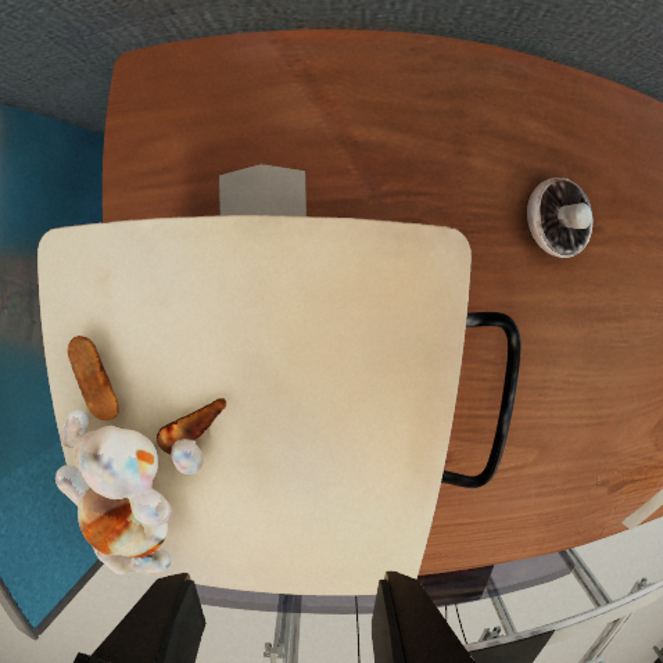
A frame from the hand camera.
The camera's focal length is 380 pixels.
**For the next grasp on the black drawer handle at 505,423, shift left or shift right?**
For the black drawer handle at 505,423, it's right.

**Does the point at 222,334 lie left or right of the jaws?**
It's left for the point at 222,334.

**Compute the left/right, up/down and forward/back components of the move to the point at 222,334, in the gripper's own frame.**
Shift 21 mm to the left, 63 mm up and 45 mm forward.

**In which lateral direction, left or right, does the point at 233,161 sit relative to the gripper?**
From what I can see, left.

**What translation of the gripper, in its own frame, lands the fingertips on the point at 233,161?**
The TCP reaches the point at 233,161 after a tool-frame translation of 37 mm to the left, 142 mm up and 147 mm forward.

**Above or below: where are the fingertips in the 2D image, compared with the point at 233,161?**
In the 2D image, the fingertips are below the point at 233,161.

